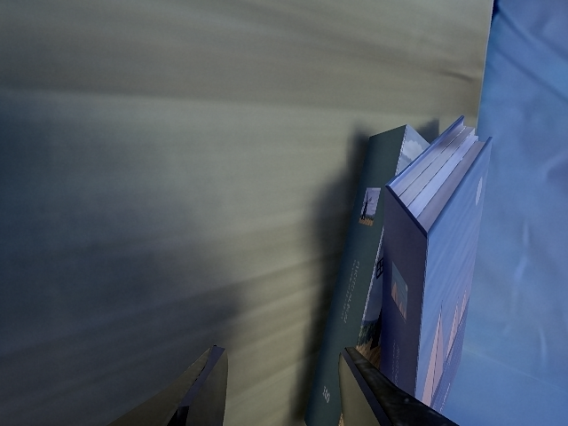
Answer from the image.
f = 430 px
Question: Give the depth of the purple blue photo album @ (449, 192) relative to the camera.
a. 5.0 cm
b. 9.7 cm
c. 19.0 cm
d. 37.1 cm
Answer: c

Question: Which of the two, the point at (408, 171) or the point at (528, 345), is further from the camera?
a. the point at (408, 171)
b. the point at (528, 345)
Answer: b

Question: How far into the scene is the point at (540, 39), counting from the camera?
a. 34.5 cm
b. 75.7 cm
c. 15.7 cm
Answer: a

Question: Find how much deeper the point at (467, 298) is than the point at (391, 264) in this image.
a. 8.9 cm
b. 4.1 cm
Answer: a

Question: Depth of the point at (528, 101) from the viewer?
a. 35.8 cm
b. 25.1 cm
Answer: a

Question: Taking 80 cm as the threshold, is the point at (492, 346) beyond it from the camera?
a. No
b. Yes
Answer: a

